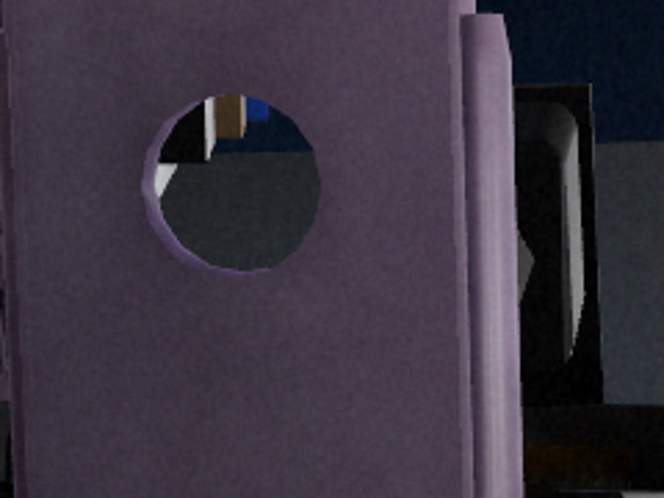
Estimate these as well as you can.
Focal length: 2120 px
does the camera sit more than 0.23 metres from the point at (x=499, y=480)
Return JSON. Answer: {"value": false}
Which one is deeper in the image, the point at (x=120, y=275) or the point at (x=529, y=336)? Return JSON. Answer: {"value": "point at (x=529, y=336)"}
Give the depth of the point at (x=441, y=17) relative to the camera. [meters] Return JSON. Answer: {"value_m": 0.119}
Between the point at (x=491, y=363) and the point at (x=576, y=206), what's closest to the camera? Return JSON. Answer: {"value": "point at (x=491, y=363)"}
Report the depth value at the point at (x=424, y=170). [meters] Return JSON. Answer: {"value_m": 0.120}
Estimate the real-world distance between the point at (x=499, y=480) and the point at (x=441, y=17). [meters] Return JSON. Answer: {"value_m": 0.027}
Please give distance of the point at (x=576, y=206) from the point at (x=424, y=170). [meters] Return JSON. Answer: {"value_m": 0.102}
